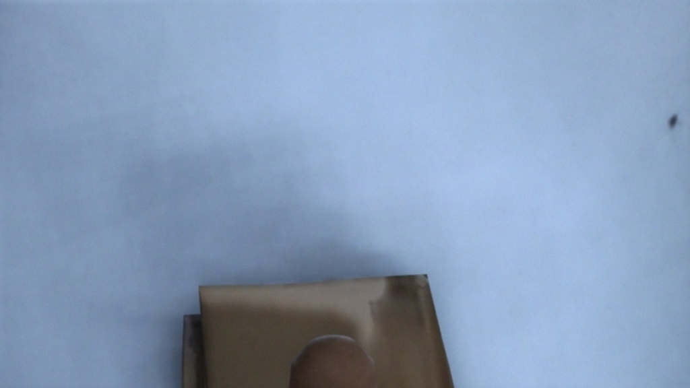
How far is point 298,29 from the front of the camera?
0.542 feet

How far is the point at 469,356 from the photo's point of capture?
7.35 inches

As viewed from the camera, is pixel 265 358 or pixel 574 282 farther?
pixel 574 282

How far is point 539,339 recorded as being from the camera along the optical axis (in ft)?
0.609

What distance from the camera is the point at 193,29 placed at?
16.5 cm

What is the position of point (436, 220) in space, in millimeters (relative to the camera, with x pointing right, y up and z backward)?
(24, -7, -177)

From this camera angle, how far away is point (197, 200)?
17.5cm

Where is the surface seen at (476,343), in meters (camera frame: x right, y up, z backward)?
(0.036, -0.041, -0.186)

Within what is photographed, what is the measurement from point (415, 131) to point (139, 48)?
71mm

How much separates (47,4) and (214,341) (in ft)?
0.294

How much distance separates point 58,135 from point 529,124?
0.118 m

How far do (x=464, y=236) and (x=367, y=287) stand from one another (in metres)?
0.043

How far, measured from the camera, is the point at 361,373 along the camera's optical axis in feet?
0.297

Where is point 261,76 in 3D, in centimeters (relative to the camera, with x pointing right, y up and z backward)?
(-2.1, 2.9, -16.8)

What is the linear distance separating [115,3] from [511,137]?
0.103 m

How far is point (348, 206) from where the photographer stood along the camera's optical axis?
176 millimetres

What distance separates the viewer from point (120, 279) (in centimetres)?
18.0

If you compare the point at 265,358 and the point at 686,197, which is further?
the point at 686,197

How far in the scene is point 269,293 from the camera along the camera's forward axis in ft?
0.484

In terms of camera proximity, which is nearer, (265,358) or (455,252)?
(265,358)

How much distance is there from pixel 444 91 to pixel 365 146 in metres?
0.024
